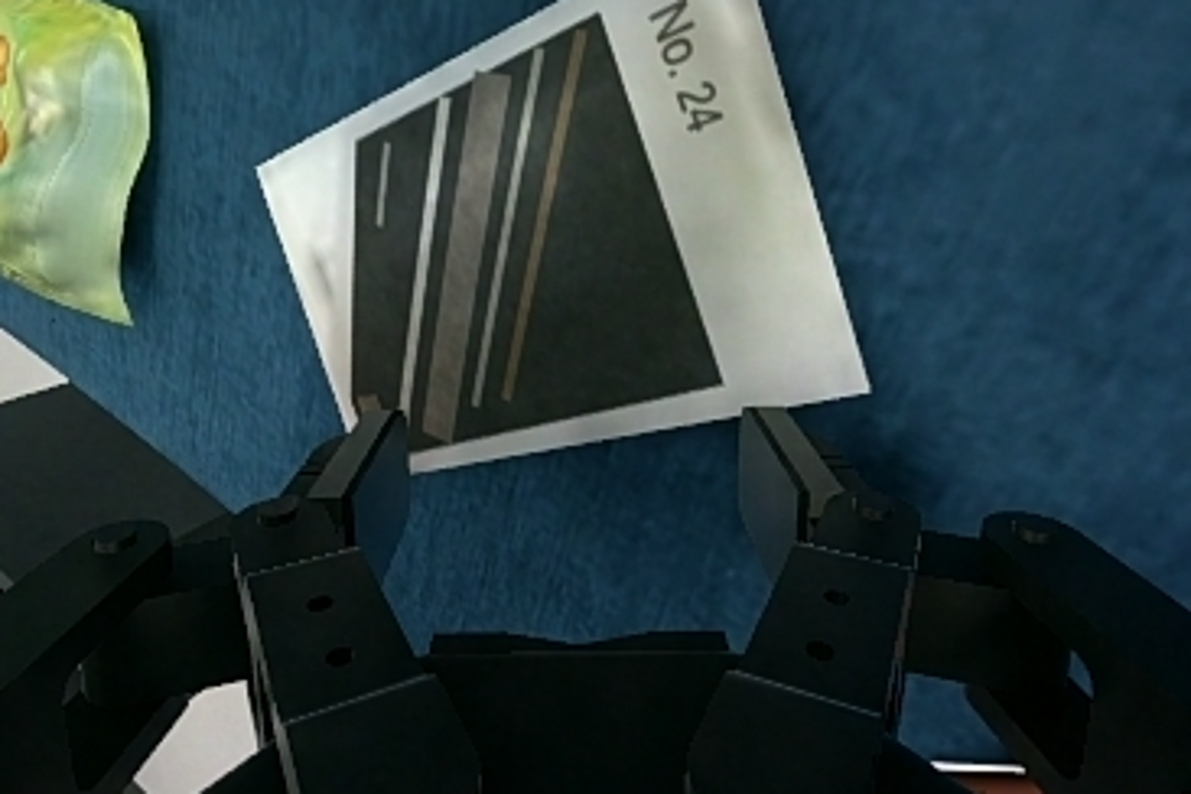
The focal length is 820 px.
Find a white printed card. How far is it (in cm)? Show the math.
Pixel: (623, 177)
Edges: (493, 36), (610, 439)
Span in pixels = √((610 − 493)² + (439 − 36)²) = 420 px
Real span ≈ 9.1 cm
Depth = focal length × real span / span in pixels = 820 × 9.1 / 420 = 17.8 cm
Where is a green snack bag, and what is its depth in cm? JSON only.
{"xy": [50, 92], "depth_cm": 23.0}
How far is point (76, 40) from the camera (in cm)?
22.9
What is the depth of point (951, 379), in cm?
14.6
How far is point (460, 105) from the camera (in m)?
0.183
